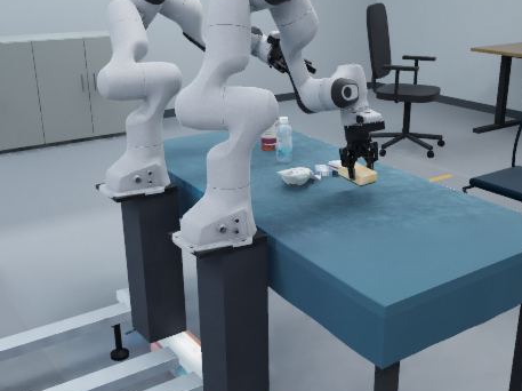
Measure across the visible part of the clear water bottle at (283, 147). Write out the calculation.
True size ~ 13.8 cm
Edge pixels: (283, 123), (283, 162)
Size in pixels = 162 - 123 = 39 px
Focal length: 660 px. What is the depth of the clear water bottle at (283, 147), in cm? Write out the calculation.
Depth = focal length * true size / size in pixels = 660 * 13.8 / 39 = 233.5 cm
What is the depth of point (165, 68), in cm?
199.1
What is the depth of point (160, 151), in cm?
206.1
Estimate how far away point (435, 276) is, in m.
1.52
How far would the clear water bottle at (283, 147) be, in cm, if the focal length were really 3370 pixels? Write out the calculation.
Depth = focal length * true size / size in pixels = 3370 * 13.8 / 39 = 1192.5 cm
